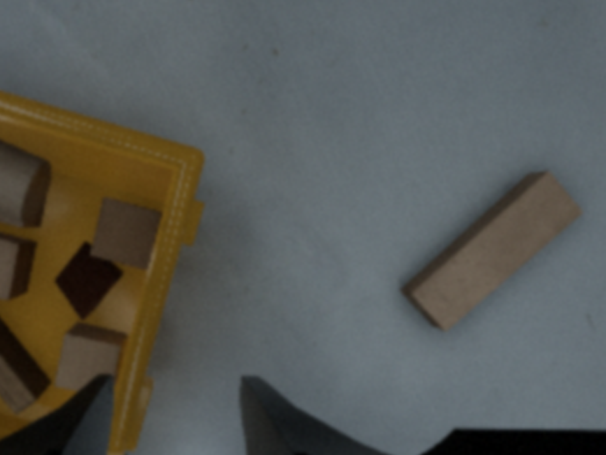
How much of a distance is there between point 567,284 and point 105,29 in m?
0.290

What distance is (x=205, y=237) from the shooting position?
26.0 cm

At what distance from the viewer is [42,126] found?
0.547ft

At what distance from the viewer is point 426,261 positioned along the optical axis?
11.50 inches

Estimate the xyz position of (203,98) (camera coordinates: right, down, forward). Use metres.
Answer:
(-0.060, -0.065, 0.259)

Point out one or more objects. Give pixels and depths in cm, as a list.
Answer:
- long rectangular wood block (493,263): 28.4 cm
- flat dark brown wooden brick (17,381): 20.1 cm
- dark red block (94,272): 22.5 cm

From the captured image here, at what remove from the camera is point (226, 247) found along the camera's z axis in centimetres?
26.3

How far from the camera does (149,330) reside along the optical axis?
0.176 metres

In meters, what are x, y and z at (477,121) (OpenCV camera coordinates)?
(0.080, -0.048, 0.297)

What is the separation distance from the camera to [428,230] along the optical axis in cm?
29.2

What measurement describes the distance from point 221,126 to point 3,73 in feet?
0.389

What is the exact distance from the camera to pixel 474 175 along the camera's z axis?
298 millimetres

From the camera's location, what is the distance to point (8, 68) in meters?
0.233
